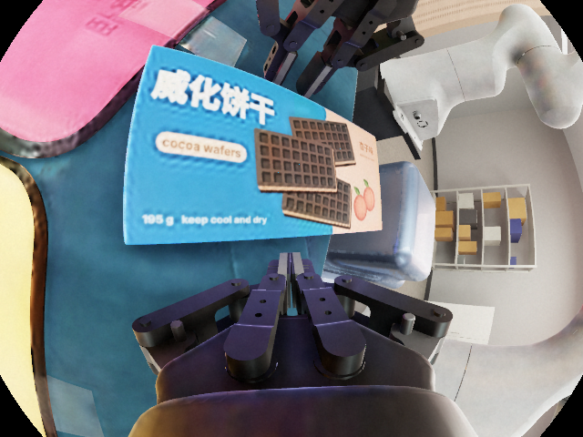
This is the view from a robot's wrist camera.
**How far away from the viewer does the spot at x=327, y=46 sit (cm)? Roughly is fine.**
Approximately 13 cm.

**How far away from the viewer does the spot at x=35, y=213 sit (cm)? Roughly is fine.**
Approximately 6 cm.

**How far away from the viewer does the spot at x=342, y=199 sit (cm)? Roughly is fine.**
Approximately 17 cm.

**How far away from the viewer does the spot at x=149, y=250 sit (cm)? Roughly is fine.**
Approximately 11 cm.

